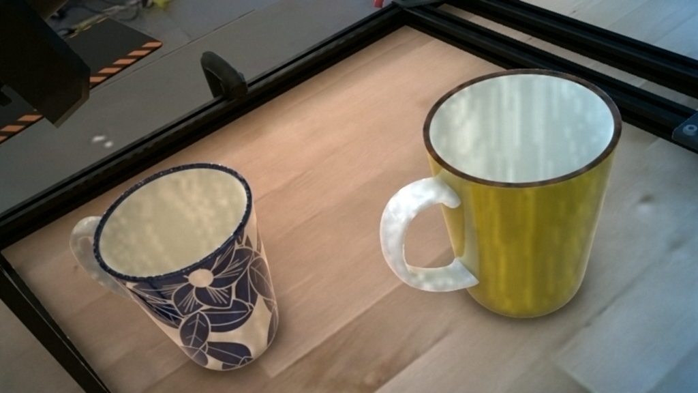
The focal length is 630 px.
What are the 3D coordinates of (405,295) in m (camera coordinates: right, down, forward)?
(0.035, 0.062, 0.395)

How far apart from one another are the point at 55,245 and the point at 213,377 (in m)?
0.20

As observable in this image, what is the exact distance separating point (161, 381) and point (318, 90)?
1.005 feet

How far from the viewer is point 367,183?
18.85 inches

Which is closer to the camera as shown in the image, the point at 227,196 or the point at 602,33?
the point at 227,196

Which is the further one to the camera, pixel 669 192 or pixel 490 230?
pixel 669 192

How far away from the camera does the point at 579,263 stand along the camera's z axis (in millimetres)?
337

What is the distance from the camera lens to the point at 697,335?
338 millimetres

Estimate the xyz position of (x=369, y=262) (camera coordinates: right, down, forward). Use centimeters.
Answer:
(1.3, 4.4, 42.0)

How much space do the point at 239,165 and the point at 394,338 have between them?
222mm

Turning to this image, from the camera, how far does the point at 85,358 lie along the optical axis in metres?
0.41

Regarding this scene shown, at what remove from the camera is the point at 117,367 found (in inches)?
15.62

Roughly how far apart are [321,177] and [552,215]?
0.768 ft

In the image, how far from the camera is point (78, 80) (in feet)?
0.84

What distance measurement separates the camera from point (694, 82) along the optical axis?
469 mm

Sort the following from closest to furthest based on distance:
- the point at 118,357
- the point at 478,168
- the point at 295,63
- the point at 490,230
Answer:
the point at 490,230 < the point at 478,168 < the point at 118,357 < the point at 295,63

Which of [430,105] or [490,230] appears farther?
[430,105]

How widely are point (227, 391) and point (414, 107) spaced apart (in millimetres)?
285

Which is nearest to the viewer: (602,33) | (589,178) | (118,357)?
(589,178)

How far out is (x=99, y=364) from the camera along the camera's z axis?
0.40 meters

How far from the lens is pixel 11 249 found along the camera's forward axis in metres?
0.50

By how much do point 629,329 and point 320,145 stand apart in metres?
0.28

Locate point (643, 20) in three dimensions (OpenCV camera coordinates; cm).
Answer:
(26.6, -15.8, 56.7)
